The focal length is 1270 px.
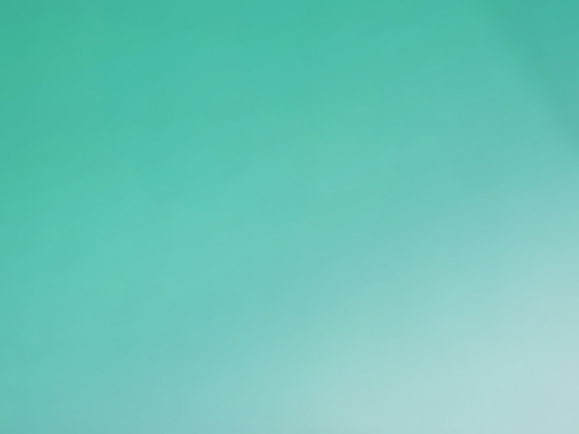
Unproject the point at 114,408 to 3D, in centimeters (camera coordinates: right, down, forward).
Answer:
(-2.0, 2.2, 15.0)

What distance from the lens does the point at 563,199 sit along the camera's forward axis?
0.149 metres

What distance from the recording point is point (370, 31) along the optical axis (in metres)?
0.151

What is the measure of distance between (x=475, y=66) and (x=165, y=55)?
3.7 centimetres

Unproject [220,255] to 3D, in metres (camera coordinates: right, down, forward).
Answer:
(-0.008, 0.005, 0.150)

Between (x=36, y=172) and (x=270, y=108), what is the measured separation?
1.13 inches

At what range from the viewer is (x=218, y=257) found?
0.493ft

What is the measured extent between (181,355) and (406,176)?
34 millimetres

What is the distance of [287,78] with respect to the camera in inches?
5.95

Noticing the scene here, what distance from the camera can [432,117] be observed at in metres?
0.150

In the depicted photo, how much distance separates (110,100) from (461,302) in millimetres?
48

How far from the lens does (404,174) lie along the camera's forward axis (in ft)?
0.492

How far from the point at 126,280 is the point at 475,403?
4.3 cm

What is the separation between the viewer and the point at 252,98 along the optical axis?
15.1 centimetres

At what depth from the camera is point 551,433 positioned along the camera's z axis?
147mm

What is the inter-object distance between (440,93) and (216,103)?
27 millimetres

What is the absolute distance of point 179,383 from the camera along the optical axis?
15.0 cm

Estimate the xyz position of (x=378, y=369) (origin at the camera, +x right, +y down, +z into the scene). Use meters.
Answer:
(0.010, 0.018, 0.149)
